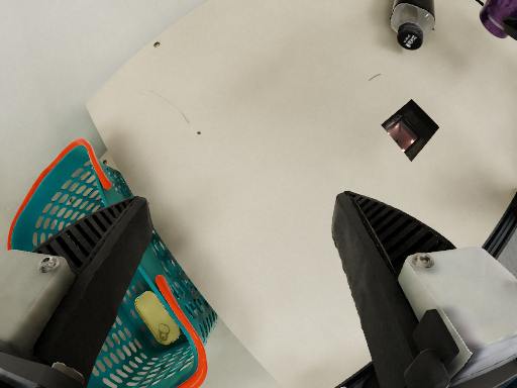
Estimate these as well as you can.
Horizontal alignment with point [318, 260] requires moving which way, left or right? Answer in a sentence. -> To grasp point [318, 260], the jaws have to slide right.
Point [154, 63] — how far ahead of the fingertips along the approach axis? Answer in a sentence. -> The axial distance from the jaws to point [154, 63] is 32.9 cm.
Approach-axis distance from fingertips to point [146, 10], please. Answer in a sentence. -> Measured along the approach axis, the fingertips are short of point [146, 10] by 32.2 cm.
How much does the wrist need to advance for the fingertips to be even with point [318, 260]? Answer in a sentence. -> The approach depth from the fingertips to point [318, 260] is about 12.7 cm.
